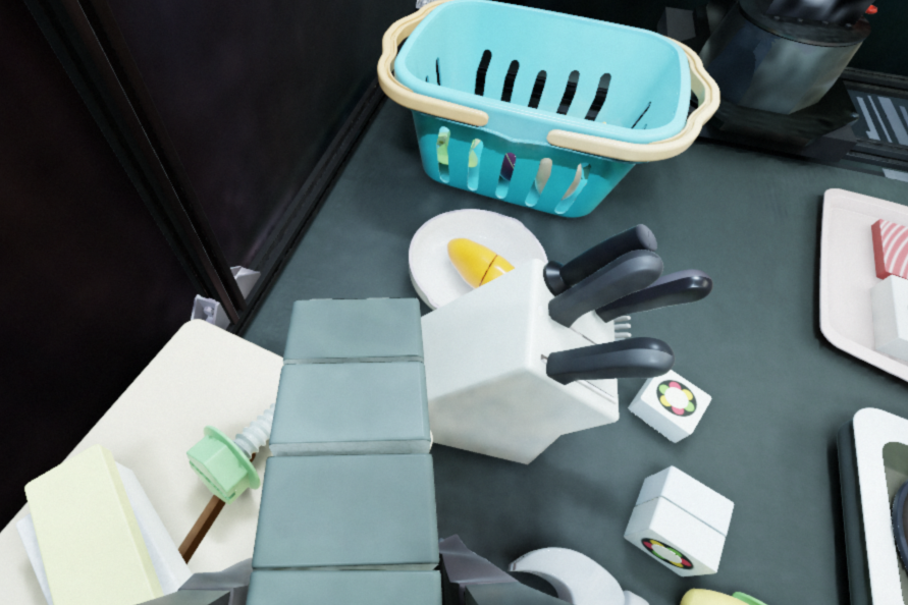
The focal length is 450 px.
Q1. Homework: in the wrist camera image, how far above or below the gripper axis is the green toy screw seen at (213, 454)? [cm]
A1. The vertical component of the green toy screw seen at (213, 454)'s offset from the gripper axis, in the wrist image, is 0.4 cm up.

Q2. side-to-side offset of the yellow block seen at (101, 542) from fingertips
[cm]
A2. To be in line with the yellow block seen at (101, 542), the fingertips should slide 9.4 cm left.

Q3. What is the lateral distance, with direction, from the gripper tips to the green toy screw seen at (213, 454)? [cm]
A3. Centering the tool tip on the green toy screw seen at (213, 454) calls for a sideways translation of 6.2 cm left.

